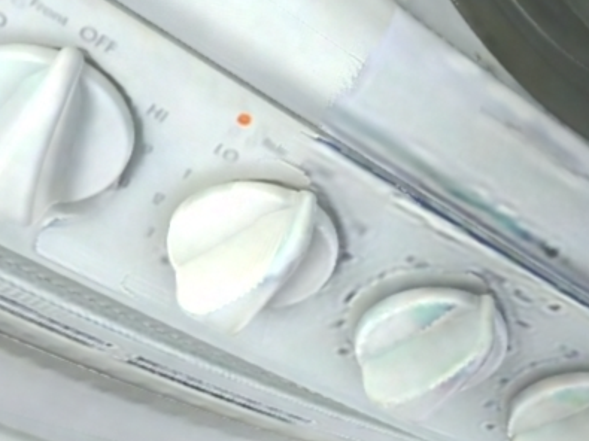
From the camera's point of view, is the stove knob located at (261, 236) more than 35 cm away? no
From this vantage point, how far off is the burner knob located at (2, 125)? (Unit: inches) That's 9.8 in.
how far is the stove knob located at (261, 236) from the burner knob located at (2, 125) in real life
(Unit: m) I get 0.074 m.
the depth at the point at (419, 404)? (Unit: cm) Its depth is about 29.8 cm.
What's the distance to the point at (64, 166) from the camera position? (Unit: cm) 25.9 cm.
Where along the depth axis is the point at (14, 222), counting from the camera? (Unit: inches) Approximately 10.0 in.
